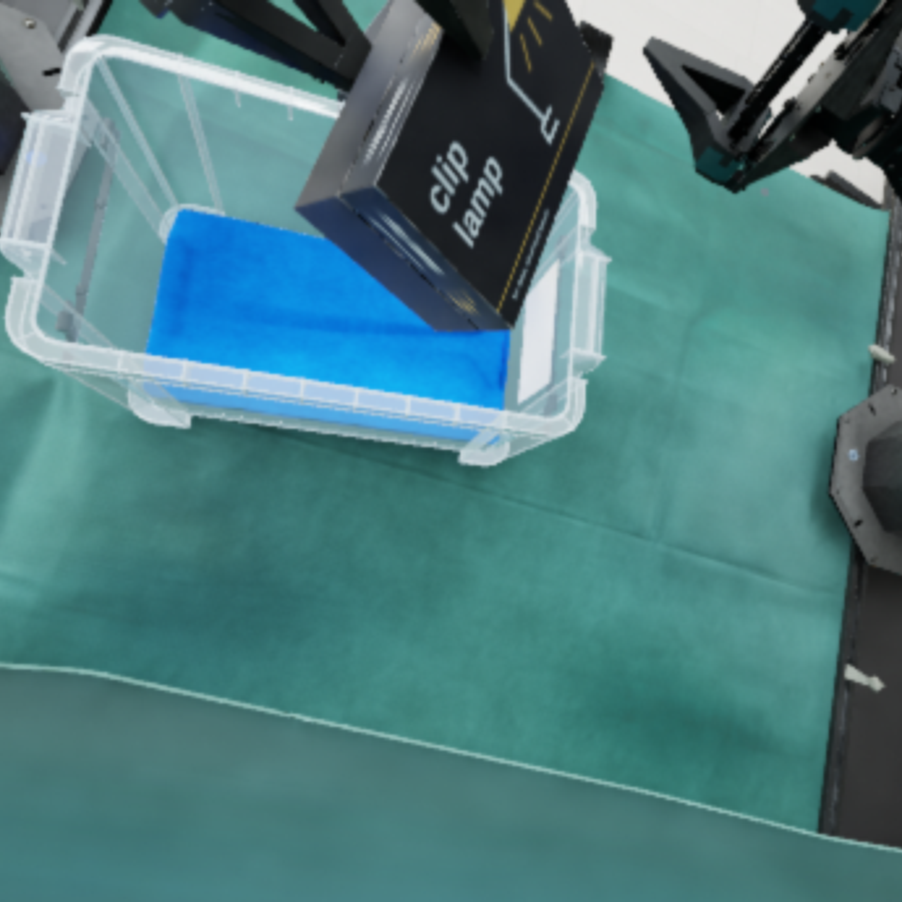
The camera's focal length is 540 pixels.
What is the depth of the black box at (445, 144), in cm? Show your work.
True size ≈ 10.4 cm
Endpoints: (342, 106), (566, 190)
Size in pixels = √((566 − 342)² + (190 − 106)²) = 239 px
Depth = focal length × true size ÷ size in pixels = 540 × 10.4 ÷ 239 = 23.5 cm
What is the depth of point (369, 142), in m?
0.193
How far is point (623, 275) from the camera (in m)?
0.557
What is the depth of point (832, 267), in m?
0.640
